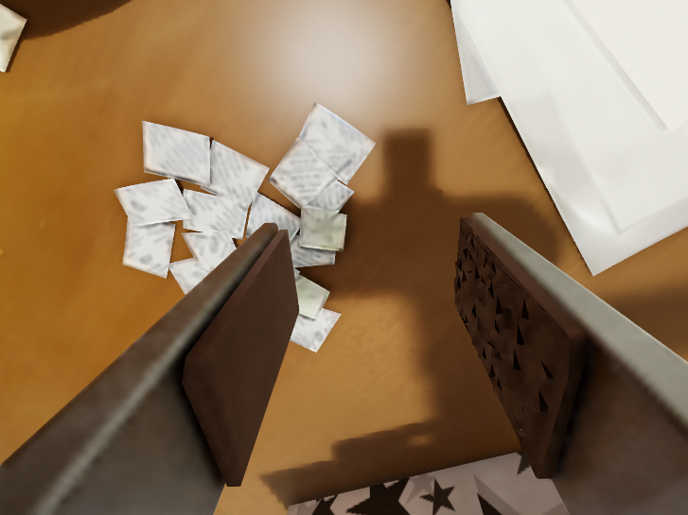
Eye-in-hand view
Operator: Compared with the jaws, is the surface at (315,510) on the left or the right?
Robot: Going by the photo, left.
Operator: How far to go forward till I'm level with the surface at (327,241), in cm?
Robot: I'd say 11.4 cm.
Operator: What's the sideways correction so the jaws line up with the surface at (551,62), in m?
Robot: I'd say 0.092 m right.
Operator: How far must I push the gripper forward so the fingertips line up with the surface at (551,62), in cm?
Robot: Still 11.1 cm.
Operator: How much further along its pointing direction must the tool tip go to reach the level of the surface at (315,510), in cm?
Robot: About 11.0 cm along the axis.
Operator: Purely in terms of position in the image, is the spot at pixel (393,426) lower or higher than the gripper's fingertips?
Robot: The spot at pixel (393,426) is lower in the image.
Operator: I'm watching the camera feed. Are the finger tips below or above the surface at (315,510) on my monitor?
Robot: In the 2D image, the finger tips are above the surface at (315,510).
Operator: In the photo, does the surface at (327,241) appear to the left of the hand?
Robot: Yes
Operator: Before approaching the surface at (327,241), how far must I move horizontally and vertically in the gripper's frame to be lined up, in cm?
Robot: The gripper should go 2.6 cm left and 3.8 cm down.
